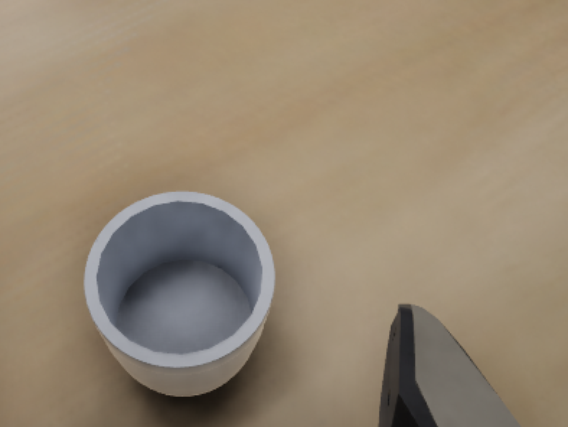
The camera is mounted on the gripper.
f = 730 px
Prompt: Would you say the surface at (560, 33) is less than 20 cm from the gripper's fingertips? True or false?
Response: true

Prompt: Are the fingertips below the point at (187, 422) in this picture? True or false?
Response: false

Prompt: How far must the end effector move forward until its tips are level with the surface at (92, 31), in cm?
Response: 8.7

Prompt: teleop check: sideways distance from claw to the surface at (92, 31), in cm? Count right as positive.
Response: -2.6

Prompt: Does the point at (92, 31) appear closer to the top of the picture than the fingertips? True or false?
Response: true

